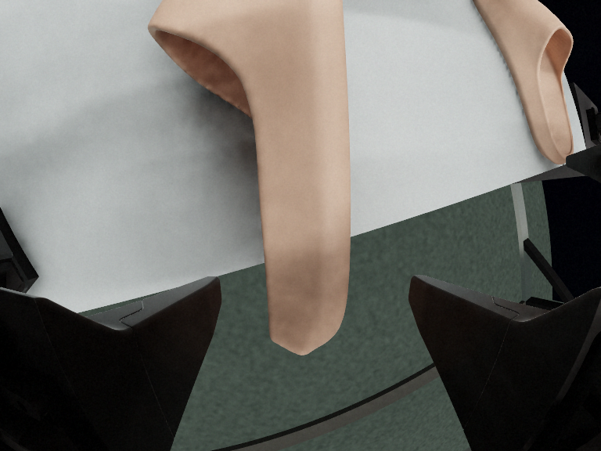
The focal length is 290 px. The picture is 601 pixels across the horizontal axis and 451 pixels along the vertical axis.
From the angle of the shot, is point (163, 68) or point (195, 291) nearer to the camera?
point (195, 291)

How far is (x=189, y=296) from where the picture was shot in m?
0.074

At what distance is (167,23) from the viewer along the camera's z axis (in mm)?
81

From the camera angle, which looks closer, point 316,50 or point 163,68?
point 316,50

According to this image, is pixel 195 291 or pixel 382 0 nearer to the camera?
pixel 195 291

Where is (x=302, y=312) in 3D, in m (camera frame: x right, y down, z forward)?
(0.001, 0.027, 0.088)

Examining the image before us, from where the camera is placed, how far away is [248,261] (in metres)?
0.168

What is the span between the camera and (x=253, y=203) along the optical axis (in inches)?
6.62

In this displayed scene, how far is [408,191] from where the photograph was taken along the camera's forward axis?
0.195 meters

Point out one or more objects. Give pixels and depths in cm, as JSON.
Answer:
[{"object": "peach slipper", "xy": [301, 139], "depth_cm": 8.1}]

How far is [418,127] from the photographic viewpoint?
0.198 meters

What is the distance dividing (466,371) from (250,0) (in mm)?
131

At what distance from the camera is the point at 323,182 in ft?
0.261

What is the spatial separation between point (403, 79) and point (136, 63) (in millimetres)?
192

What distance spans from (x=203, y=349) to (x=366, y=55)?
0.212 m

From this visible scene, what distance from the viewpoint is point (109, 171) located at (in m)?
0.145

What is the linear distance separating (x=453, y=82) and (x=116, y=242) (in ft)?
0.935

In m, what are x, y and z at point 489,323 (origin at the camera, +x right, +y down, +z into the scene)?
(0.045, 0.023, 0.056)
